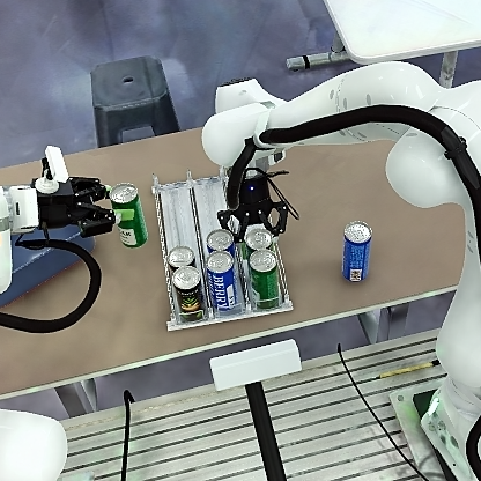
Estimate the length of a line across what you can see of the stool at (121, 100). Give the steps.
Physical span ≈ 27.1 cm
Endpoints: (92, 107), (169, 91)
Span in the image = sqrt((169 - 92)^2 + (107 - 91)^2) = 79 px
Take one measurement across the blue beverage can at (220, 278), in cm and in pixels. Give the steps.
Physical span ≈ 5.2 cm
Endpoints: (208, 280), (235, 276)
Span in the image = sqrt((235 - 208)^2 + (280 - 276)^2) = 27 px
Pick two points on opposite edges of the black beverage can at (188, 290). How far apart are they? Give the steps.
Physical span ≈ 9.1 cm
Endpoints: (184, 266), (192, 312)
Span in the image = sqrt((192 - 184)^2 + (312 - 266)^2) = 47 px
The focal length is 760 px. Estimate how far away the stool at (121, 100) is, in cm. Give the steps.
Distance = focal length * physical span / span in the image = 760 * 27.1 / 79 = 260.7 cm
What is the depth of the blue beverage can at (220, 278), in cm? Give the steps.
Distance = focal length * physical span / span in the image = 760 * 5.2 / 27 = 146.4 cm
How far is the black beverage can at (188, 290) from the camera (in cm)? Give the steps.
Distance = focal length * physical span / span in the image = 760 * 9.1 / 47 = 147.1 cm
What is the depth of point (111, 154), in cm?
181.7
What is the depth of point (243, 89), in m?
1.363
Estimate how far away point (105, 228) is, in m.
1.356
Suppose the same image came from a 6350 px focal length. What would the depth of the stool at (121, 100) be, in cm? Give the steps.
Distance = focal length * physical span / span in the image = 6350 * 27.1 / 79 = 2178.3 cm
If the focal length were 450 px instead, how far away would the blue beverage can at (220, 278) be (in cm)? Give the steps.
Distance = focal length * physical span / span in the image = 450 * 5.2 / 27 = 86.7 cm
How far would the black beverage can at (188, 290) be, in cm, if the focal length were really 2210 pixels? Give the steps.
Distance = focal length * physical span / span in the image = 2210 * 9.1 / 47 = 427.9 cm
